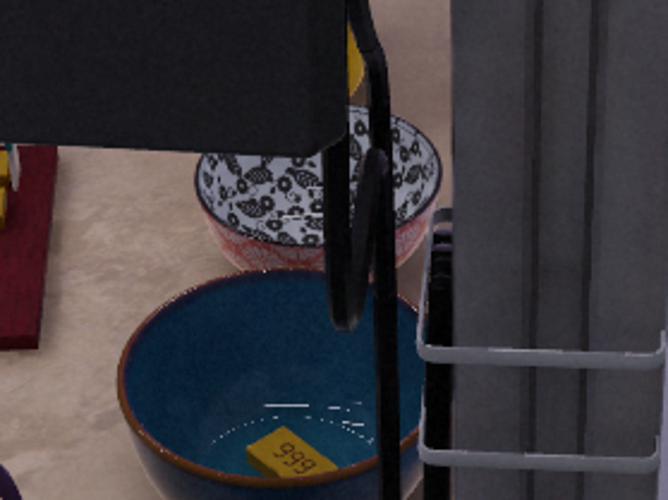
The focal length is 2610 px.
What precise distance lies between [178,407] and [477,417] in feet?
2.133

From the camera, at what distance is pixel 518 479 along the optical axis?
1.688ft

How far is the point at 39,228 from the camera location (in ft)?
4.194

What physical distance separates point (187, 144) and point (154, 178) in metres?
0.920

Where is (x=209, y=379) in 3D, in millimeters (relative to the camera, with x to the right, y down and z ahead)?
(-55, 57, 1159)

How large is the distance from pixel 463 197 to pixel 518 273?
2.0cm

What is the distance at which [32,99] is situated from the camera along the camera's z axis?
43.2cm

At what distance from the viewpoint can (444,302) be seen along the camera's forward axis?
49.3 centimetres

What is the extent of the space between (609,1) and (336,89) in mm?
76

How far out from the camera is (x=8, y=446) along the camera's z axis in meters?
1.167

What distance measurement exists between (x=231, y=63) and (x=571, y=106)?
0.099 m

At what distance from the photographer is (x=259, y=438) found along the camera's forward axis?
3.786ft

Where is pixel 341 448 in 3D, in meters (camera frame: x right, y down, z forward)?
(0.003, 0.087, 1.147)

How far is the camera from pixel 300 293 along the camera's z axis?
1.155 meters

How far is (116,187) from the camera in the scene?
132.1 centimetres

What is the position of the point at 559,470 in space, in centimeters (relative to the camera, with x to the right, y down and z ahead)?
(4.3, 4.2, 50.3)

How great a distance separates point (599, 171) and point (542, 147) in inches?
0.62

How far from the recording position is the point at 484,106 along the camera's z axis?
0.461 m
